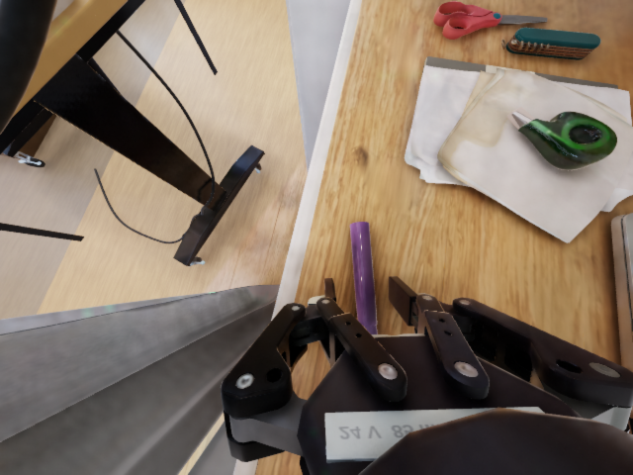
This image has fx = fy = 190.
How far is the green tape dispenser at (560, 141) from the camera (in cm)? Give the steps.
Real size ≈ 5.6 cm
Edge pixels: (559, 169), (563, 111)
Apparent size = √((563 − 559)² + (169 − 111)²) = 58 px
Depth = focal length × real size / apparent size = 190 × 5.6 / 58 = 18.3 cm
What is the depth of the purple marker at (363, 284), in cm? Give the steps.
Real size ≈ 9.2 cm
Edge pixels: (359, 221), (367, 326)
Apparent size = √((367 − 359)² + (326 − 221)²) = 105 px
Depth = focal length × real size / apparent size = 190 × 9.2 / 105 = 16.6 cm
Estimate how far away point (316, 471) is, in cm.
4.7
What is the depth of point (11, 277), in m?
0.950
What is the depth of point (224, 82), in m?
1.145
